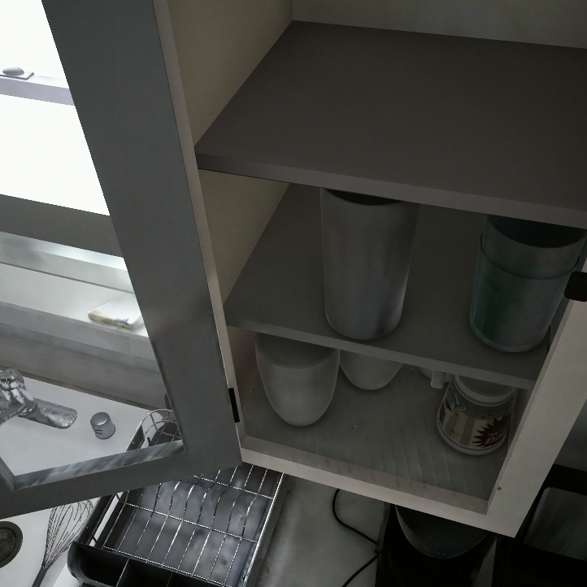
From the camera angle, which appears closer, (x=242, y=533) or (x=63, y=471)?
(x=63, y=471)

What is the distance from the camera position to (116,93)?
0.42m

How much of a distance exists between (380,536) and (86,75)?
39.33 inches

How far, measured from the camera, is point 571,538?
3.489 ft

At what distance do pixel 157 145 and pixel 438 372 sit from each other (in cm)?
46.1

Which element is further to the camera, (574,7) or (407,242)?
(574,7)

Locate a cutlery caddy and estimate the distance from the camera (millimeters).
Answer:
[149,583], 1143 millimeters

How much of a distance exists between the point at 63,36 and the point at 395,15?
42.1 cm

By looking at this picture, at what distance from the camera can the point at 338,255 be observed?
58.3 cm

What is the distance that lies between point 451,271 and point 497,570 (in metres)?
0.76

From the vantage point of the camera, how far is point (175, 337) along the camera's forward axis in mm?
602

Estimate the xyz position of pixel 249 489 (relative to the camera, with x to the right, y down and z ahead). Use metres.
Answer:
(-0.091, 0.400, 1.308)

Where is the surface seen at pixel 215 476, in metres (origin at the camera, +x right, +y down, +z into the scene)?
(-0.161, 0.381, 1.328)

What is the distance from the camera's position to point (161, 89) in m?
0.43

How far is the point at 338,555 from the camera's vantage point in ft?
4.01

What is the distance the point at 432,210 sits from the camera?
805mm

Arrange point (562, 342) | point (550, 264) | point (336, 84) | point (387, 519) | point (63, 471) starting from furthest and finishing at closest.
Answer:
point (387, 519)
point (63, 471)
point (336, 84)
point (550, 264)
point (562, 342)

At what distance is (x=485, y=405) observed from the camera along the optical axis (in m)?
0.73
